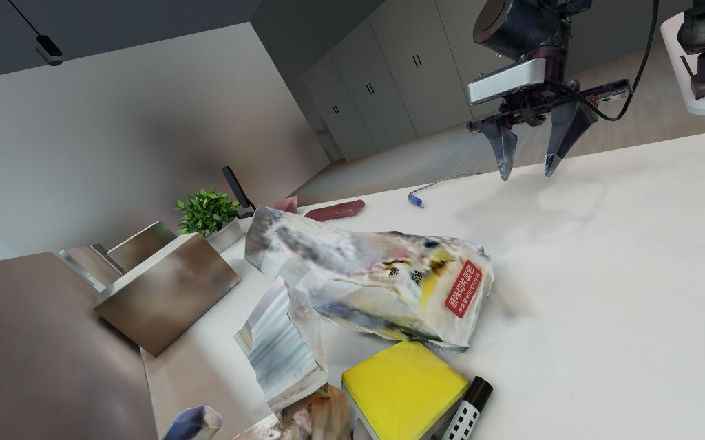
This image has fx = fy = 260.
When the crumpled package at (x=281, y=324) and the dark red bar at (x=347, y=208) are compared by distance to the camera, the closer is the crumpled package.
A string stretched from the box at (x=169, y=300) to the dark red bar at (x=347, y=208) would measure 51.7 centimeters.
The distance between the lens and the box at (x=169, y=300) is 65.4 centimeters.
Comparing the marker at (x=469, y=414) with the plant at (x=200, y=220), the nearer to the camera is the marker.
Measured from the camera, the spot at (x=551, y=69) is 31.2 centimeters away.
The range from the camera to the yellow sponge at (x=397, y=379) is 23.0 centimeters.
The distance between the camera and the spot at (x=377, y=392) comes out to 21.5 centimeters.
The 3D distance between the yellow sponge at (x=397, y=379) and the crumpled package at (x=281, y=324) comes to 11.5 centimeters.
